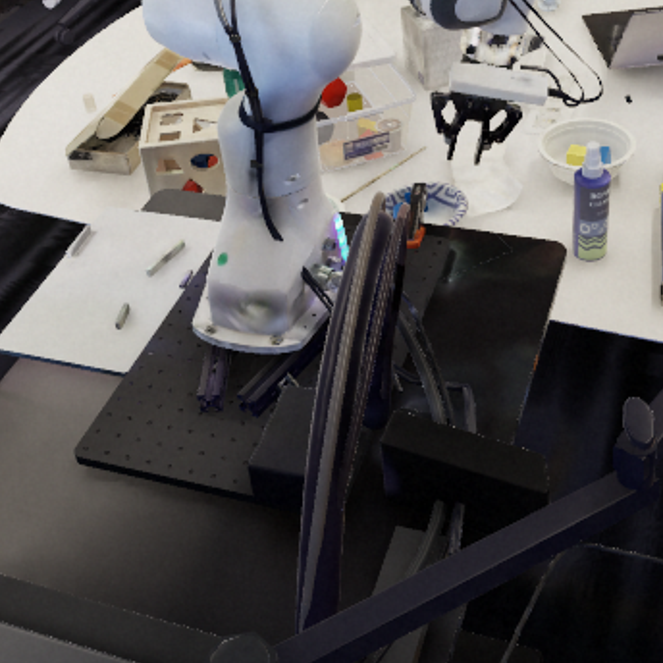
**Question:** Roughly how far is the bundled cords seen at [349, 459] from the white rectangular panel seen at [124, 266] in the actual scene?
(a) 119.8 centimeters
(b) 74.2 centimeters
**Answer:** b

**Question:** In three-dimensional space, how far apart are the spot at [72, 604] and the spot at [536, 340]?
(a) 59.5 centimeters
(b) 29.2 centimeters
(c) 85.0 centimeters
(d) 41.7 centimeters
**Answer:** a

**Question:** Determine whether the white rectangular panel seen at [124, 266] is positioned farther from the camera than the bundled cords seen at [349, 459].
(a) Yes
(b) No
**Answer:** a

